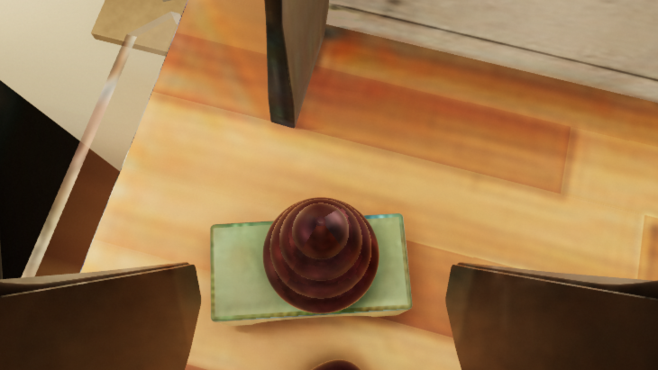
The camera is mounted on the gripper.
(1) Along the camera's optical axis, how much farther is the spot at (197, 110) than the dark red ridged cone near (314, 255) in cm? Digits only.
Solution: 8.8
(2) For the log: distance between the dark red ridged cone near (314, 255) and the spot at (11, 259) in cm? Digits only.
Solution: 37.3
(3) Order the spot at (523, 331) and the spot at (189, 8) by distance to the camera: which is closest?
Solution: spot at (523, 331)
